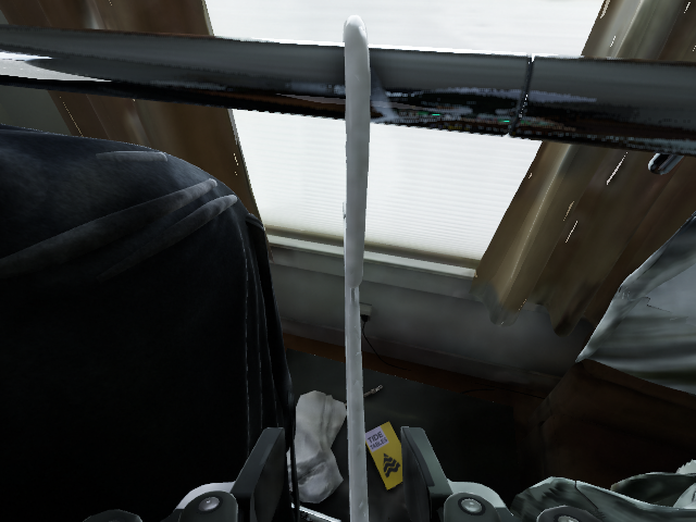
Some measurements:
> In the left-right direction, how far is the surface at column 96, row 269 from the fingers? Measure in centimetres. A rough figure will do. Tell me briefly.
Should be 18 cm to the left.
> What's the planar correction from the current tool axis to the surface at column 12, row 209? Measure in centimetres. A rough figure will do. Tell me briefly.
Go 21 cm to the left and 11 cm up.
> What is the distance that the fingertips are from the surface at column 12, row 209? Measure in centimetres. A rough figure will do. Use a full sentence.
The fingertips are 25 cm from the surface at column 12, row 209.
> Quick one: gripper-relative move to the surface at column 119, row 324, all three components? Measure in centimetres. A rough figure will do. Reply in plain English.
Should be 17 cm to the left, 3 cm up and 12 cm forward.
